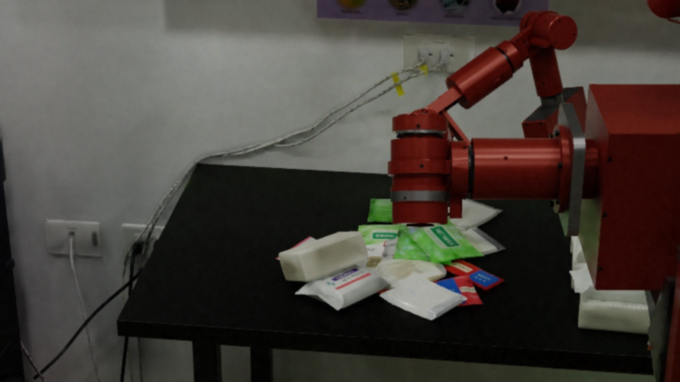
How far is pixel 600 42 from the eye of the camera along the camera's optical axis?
264.8 centimetres

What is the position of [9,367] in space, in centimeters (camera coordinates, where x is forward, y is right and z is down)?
(295.2, -66.6, 35.6)

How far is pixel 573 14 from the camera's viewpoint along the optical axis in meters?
2.631

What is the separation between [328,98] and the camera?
276.3 cm

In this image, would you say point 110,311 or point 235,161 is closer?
point 235,161

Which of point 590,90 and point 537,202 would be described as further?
point 537,202

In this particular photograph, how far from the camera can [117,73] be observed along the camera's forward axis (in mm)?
2797

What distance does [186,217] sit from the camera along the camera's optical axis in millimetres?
2650

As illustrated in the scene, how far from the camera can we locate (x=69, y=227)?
2.950 metres

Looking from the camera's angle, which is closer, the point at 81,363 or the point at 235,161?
the point at 235,161

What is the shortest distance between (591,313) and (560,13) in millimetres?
619

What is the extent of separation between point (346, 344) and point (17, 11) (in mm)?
974

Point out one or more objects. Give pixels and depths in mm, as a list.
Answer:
- toothpaste packet (455, 286): 2405 mm
- green wipes pack (407, 248): 2509 mm
- white rectangular block (302, 259): 2361 mm

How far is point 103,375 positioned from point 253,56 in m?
0.813

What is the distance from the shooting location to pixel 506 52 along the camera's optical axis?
228.0 centimetres

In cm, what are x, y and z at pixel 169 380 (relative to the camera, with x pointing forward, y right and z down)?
(309.0, -36.0, 40.1)

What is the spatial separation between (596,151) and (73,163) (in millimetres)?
1305

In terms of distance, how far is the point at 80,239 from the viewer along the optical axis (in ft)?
9.707
